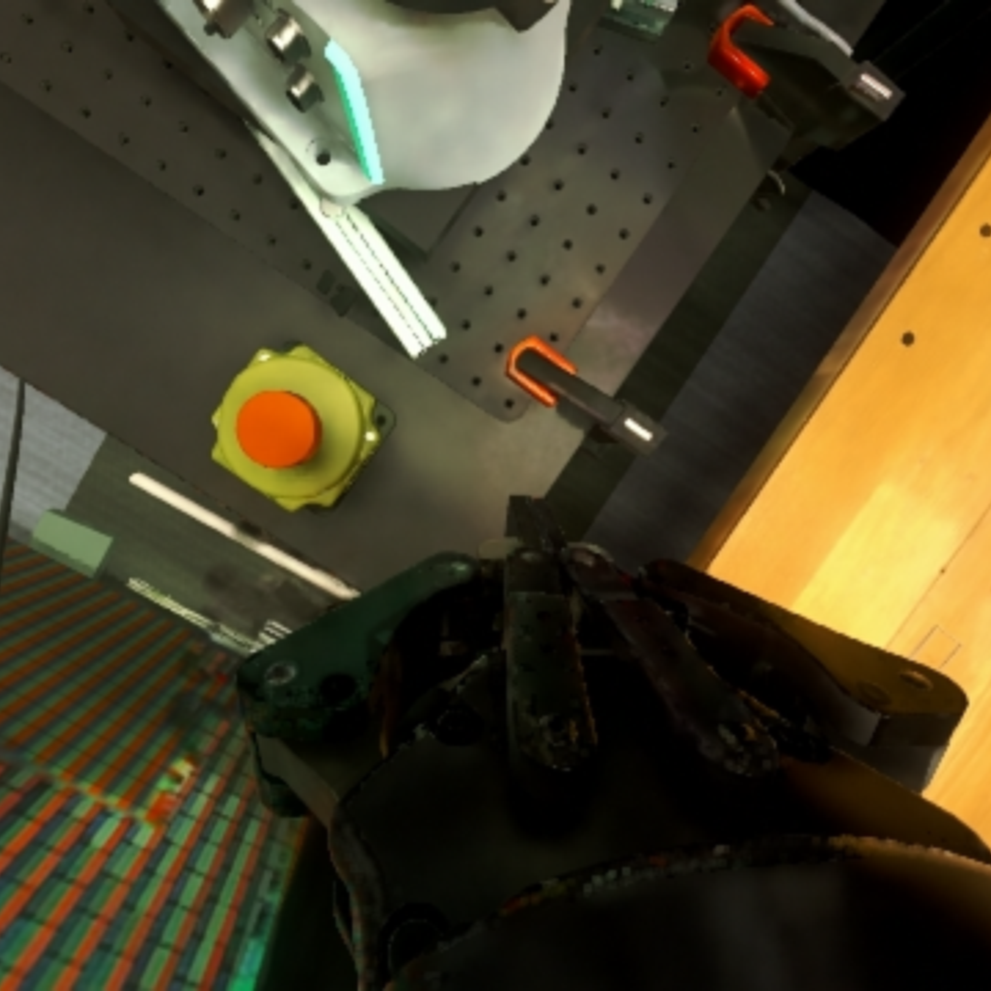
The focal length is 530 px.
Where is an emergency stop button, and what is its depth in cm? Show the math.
Location: (293, 439)
Edges: (231, 382), (360, 473)
Apparent size = √((360 - 231)² + (473 - 382)²) = 158 px
Physical size ≈ 8.4 cm
Distance = focal length × physical size / apparent size = 530 × 8.4 / 158 = 28.2 cm
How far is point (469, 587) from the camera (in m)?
0.116
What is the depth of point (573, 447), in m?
0.359
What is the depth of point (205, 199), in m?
0.319
